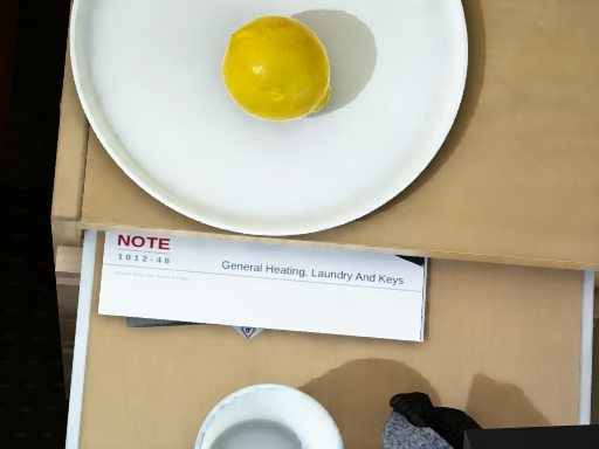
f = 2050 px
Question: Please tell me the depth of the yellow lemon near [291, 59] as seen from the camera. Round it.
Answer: 1.3m

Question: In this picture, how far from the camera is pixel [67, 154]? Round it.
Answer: 1.3m

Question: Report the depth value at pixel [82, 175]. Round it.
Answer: 1.3m

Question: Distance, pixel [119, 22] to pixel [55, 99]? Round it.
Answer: 0.8m

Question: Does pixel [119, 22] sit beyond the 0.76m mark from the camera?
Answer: yes

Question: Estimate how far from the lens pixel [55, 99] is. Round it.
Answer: 2.1m

